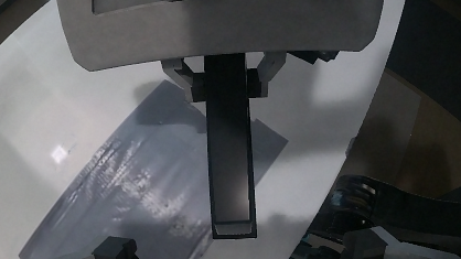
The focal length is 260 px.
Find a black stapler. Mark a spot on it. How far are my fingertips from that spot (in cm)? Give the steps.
Where the fingertips would meet: at (239, 255), depth ≈ 8.8 cm
Black stapler: at (226, 170), depth ≈ 16.0 cm
Forward = object depth − fingertip depth = 16.0 − 8.8 = 7.2 cm
Right of the fingertips ≈ -0.5 cm
Down from the fingertips ≈ -2.4 cm
Distance = √(forward² + right² + down²) = √(7.2² + (-0.5)² + (-2.4)²) = 7.6 cm
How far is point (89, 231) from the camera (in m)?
0.25
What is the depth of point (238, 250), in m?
0.24
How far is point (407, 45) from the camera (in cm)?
138.7
